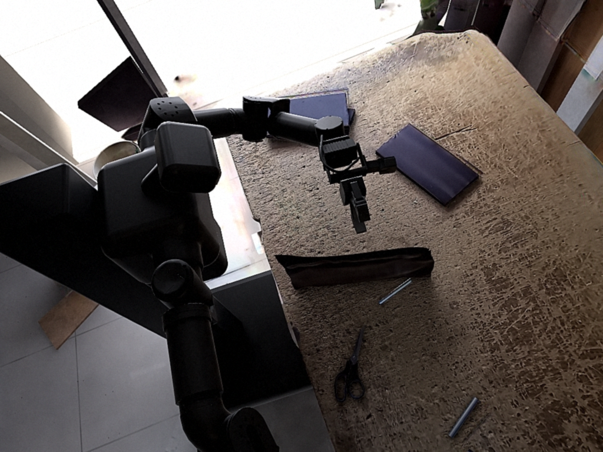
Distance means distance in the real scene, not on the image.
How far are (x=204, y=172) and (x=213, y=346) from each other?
0.333 m

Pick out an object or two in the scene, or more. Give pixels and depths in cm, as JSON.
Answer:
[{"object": "black handled scissors", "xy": [353, 364], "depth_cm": 121.1}, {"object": "dark rectangular slab", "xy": [429, 166], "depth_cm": 145.5}]

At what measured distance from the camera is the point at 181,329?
793 mm

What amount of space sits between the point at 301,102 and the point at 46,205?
1037 millimetres

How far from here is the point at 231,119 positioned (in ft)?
4.024

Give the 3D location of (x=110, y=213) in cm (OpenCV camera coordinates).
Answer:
(-40.6, -2.6, 91.2)

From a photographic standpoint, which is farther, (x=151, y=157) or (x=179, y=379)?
(x=151, y=157)

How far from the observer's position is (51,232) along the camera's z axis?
0.858 metres

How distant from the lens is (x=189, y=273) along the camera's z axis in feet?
2.725

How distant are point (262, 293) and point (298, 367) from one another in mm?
383

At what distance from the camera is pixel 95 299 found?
113.8 cm

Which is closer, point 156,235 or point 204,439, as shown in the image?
point 204,439

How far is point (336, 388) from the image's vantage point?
1.187m

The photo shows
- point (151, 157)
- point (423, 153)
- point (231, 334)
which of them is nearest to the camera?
point (151, 157)

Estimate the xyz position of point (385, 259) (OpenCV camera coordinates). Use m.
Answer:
(0.232, 0.094, 1.189)

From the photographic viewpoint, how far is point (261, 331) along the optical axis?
1.952 meters

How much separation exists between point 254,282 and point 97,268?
3.607ft

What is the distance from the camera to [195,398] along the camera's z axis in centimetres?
73.5
